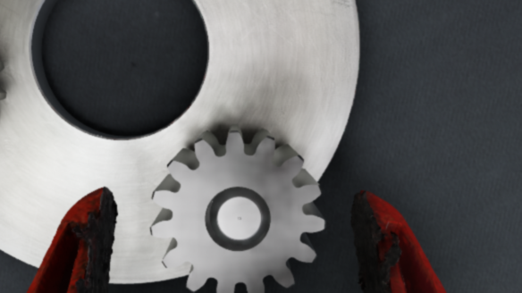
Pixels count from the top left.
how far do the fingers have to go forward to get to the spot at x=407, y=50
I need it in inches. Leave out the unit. 2.0
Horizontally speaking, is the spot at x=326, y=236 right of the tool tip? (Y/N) Y
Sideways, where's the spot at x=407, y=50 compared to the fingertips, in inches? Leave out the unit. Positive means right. +2.0
